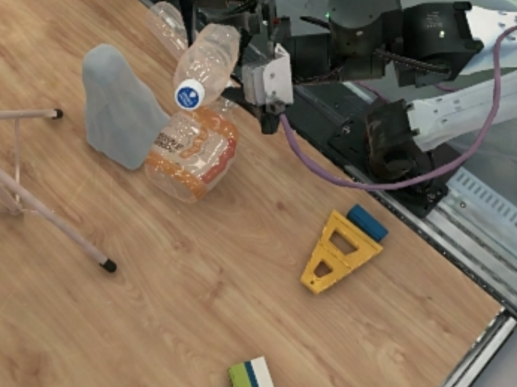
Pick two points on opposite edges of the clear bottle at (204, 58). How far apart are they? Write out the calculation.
True size ≈ 5.8 cm
Edge pixels: (188, 48), (229, 74)
Size in the image = √((229 - 188)² + (74 - 48)²) = 49 px
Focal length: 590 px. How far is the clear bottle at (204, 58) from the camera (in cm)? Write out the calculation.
Depth = focal length · true size / size in the image = 590 · 5.8 / 49 = 69.8 cm
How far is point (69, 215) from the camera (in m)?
0.945
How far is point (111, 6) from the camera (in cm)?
111.0
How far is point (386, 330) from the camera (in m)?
0.870
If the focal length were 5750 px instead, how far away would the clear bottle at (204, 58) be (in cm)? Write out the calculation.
Depth = focal length · true size / size in the image = 5750 · 5.8 / 49 = 680.6 cm
